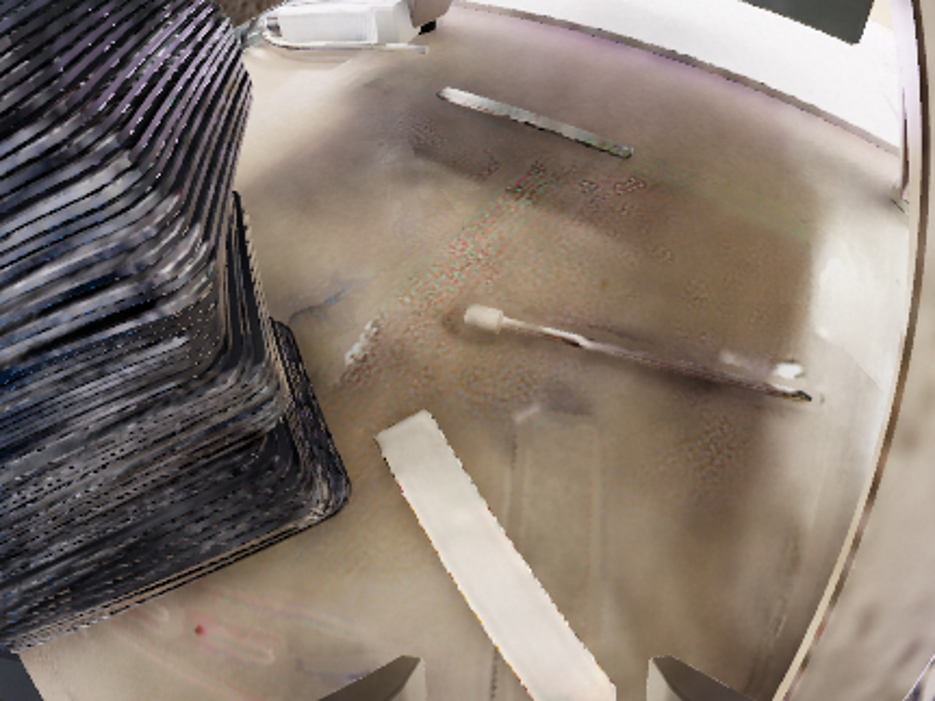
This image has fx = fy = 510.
right shift needed to reach the white stick seen at 458,545? (yes/no)
no
What lateral and vertical jog brings the TCP onto the line toward the surface at 118,576, in centimeters?
10.7 centimeters left, 0.5 centimeters up
Could you say whether the surface at 573,686 or the surface at 254,517 is closer to the end effector tips?
the surface at 573,686
